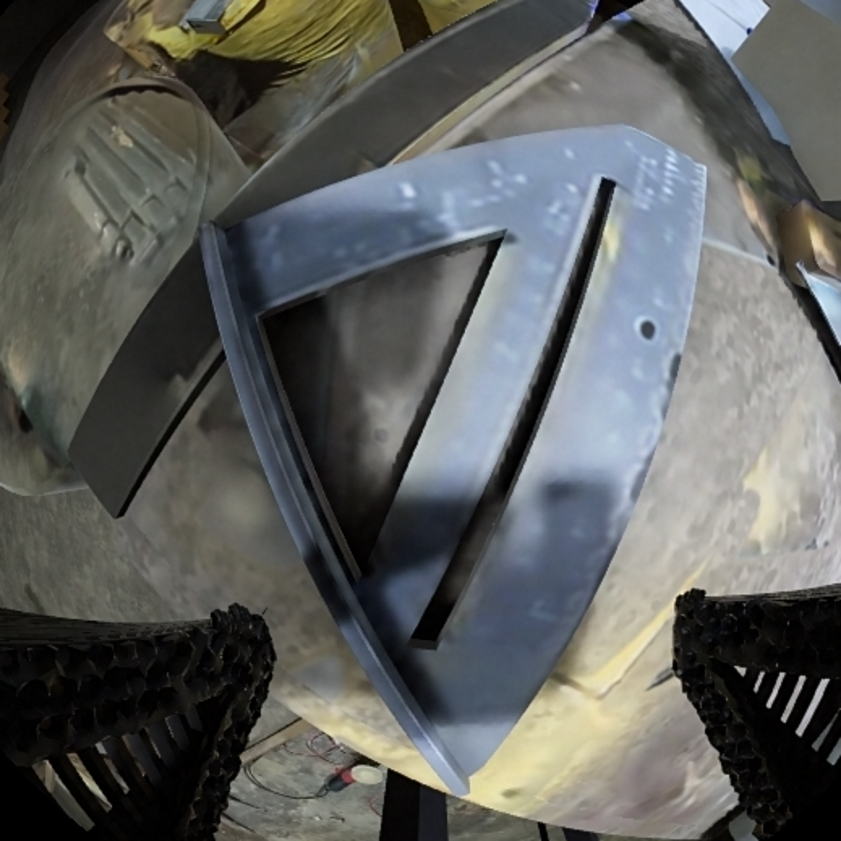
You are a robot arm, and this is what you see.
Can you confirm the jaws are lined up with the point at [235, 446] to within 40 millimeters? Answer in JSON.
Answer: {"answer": false}
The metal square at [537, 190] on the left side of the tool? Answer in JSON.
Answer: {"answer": false}
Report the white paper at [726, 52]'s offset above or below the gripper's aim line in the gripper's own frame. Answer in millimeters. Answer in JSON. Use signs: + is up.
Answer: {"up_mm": 246}
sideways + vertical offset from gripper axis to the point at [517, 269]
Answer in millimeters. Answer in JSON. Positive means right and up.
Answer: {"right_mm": 12, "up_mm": 86}
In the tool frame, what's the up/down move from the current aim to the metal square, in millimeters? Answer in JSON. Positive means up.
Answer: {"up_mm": 112}
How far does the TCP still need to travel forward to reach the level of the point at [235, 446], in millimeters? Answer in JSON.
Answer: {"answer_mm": 31}
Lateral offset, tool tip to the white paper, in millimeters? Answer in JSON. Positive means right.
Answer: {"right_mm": 158}
